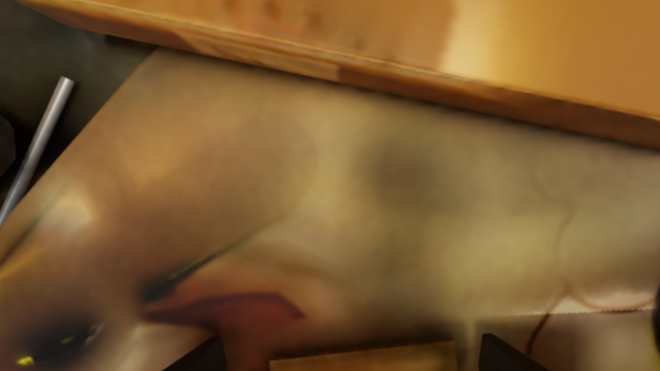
Question: What's the range from the camera to the steel rod @ [22, 185] in mm?
Answer: 123

Question: If you stretched a string from the small wooden strip @ [363, 368] straight to the steel rod @ [22, 185], how long would it be in mm?
Answer: 141

Question: Camera distance of the small wooden strip @ [363, 368] in mm?
Answer: 108

Question: Does the spot at [536, 110] lie farther from the camera than the spot at [519, 305]? Reply YES or NO.
Answer: NO

Question: Can you tell how far the spot at [457, 194] is from the camera in mm?
Answer: 105

Question: distance from camera to the spot at [643, 147] in mm?
Answer: 100

Question: Measure the spot at [643, 147] to the spot at [519, 305], straight line. Give it in mm.
Answer: 64

